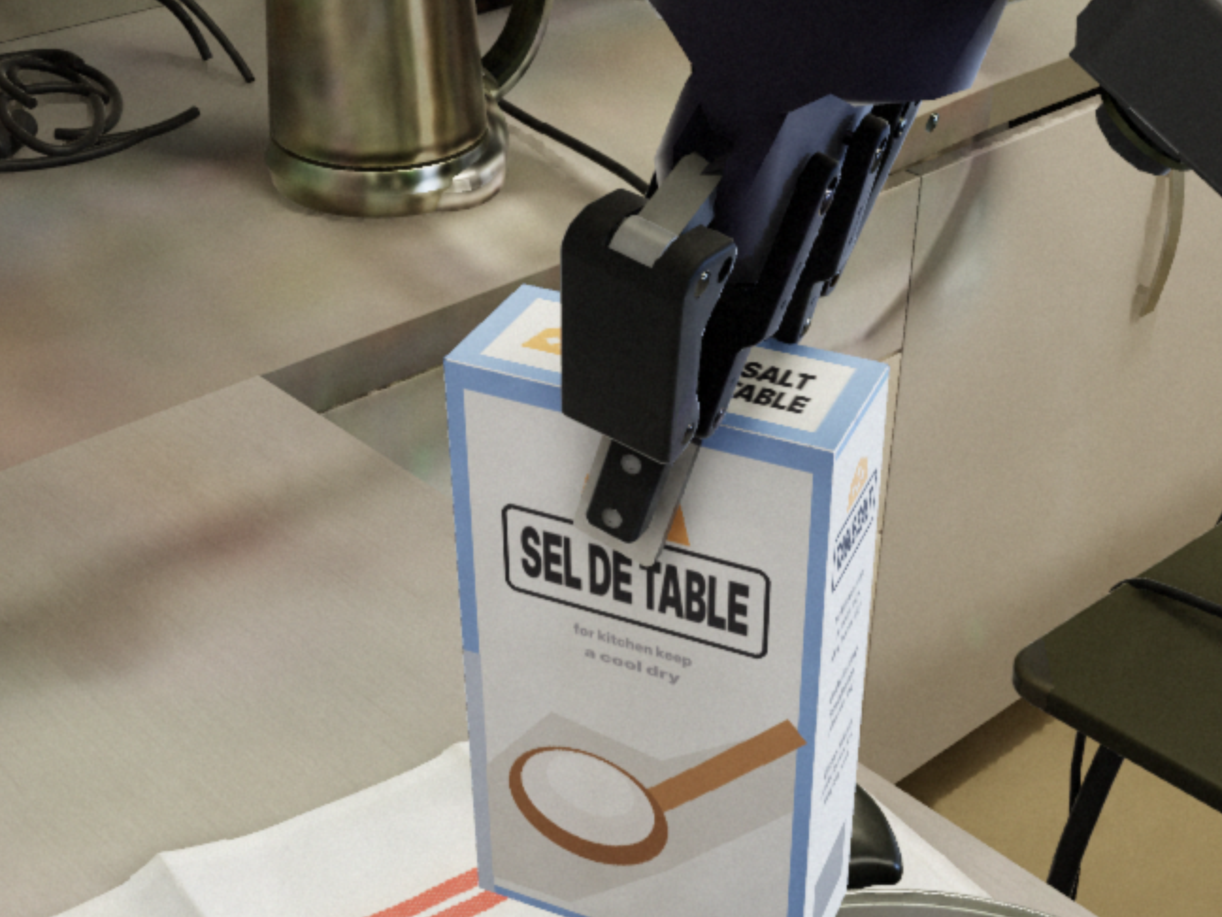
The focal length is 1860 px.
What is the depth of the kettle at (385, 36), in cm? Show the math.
Real size ≈ 19.2 cm
Endpoints: (266, 36), (543, 36)
Size in the image = 543 - 266 = 277 px
Depth = focal length * real size / size in the image = 1860 * 19.2 / 277 = 128.9 cm
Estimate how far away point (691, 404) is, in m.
0.384
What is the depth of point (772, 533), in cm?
42.2
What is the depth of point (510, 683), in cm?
48.3
